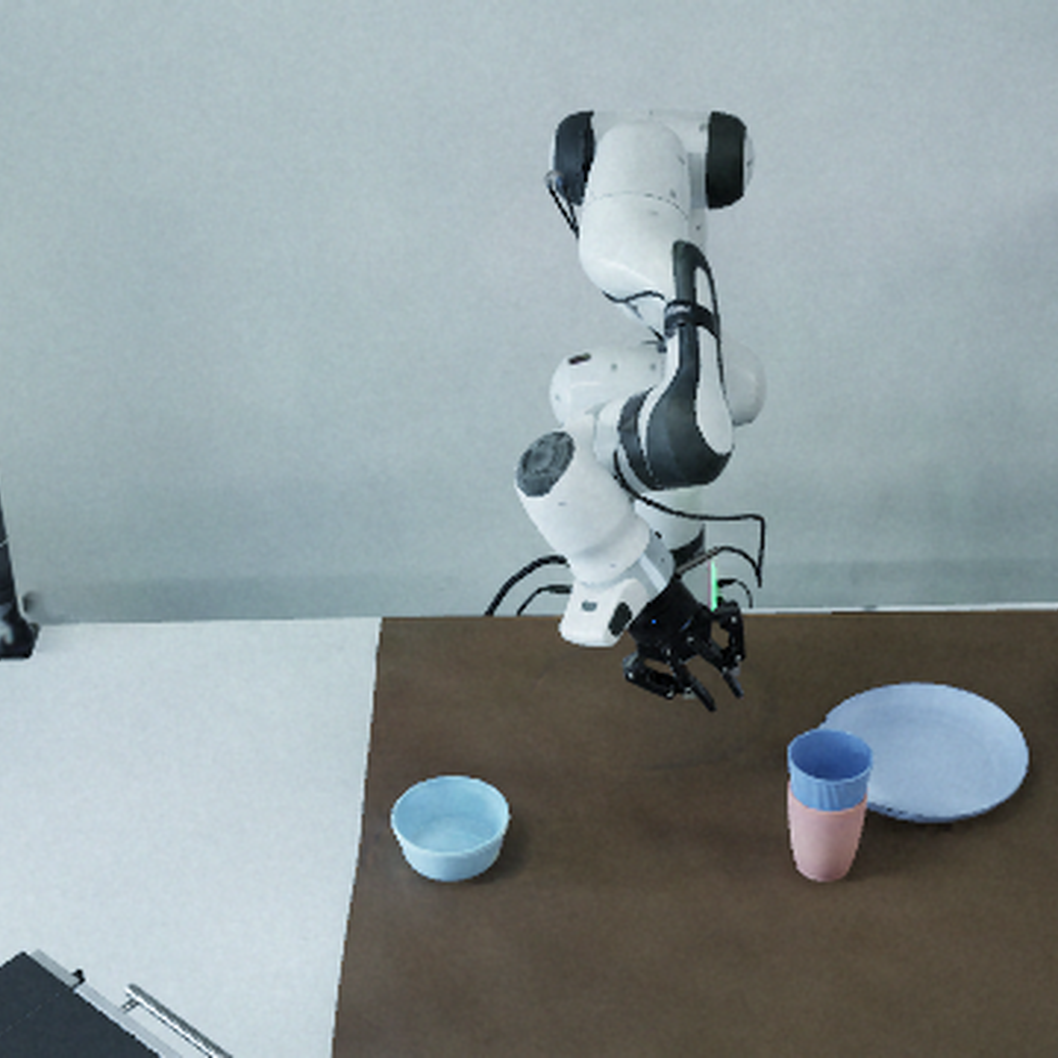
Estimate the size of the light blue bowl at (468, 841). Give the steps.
Real span ≈ 11.5 cm
Edges: (393, 828), (504, 828)
Span in the image = 504 - 393 = 111 px
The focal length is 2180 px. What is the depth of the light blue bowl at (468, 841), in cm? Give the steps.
Distance from the camera = focal length * real span / span in the image = 2180 * 11.5 / 111 = 225.9 cm
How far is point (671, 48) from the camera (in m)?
2.84
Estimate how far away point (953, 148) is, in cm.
290.7
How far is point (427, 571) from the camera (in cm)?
331.5
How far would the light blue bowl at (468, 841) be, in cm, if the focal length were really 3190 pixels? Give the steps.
Distance from the camera = focal length * real span / span in the image = 3190 * 11.5 / 111 = 330.5 cm
